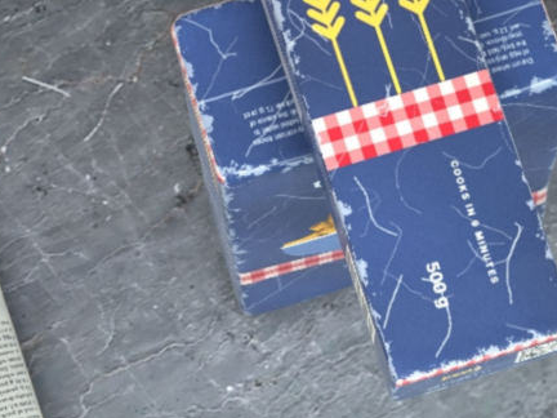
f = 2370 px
What's the depth of the spot at pixel (320, 132) in this frame?
Answer:
853 mm.
Say the depth of the narrow blue pasta box located at (484, 274).
Answer:
837 mm.
From where this photo was taken, how far away is the spot at pixel (544, 130)?
Answer:
933 mm.
How far apart, point to point, are the spot at pixel (320, 132) and the narrow blue pasta box located at (484, 274)?
Answer:
78 mm.
Does the spot at pixel (522, 307) sit beyond the 400 mm mark from the camera? Write 1 for yes and 0 for no.
Answer:
1
